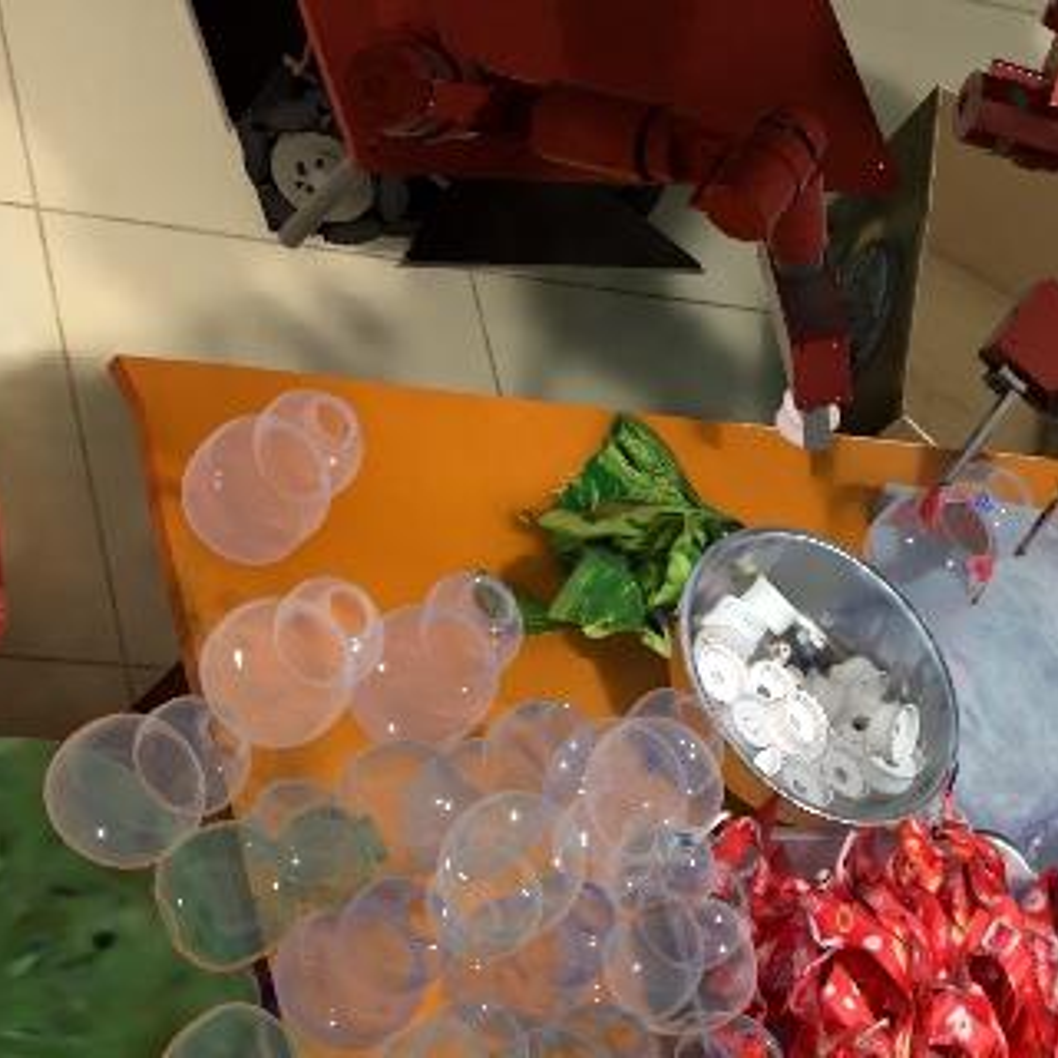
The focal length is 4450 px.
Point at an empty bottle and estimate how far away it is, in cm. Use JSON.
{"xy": [262, 666], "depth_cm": 300.7}
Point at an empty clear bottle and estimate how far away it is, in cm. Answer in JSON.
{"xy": [94, 785], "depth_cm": 287.8}
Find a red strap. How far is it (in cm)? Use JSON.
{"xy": [795, 957], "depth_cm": 316.0}
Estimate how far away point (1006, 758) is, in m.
3.480
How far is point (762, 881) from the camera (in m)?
3.224
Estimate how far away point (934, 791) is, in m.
3.335
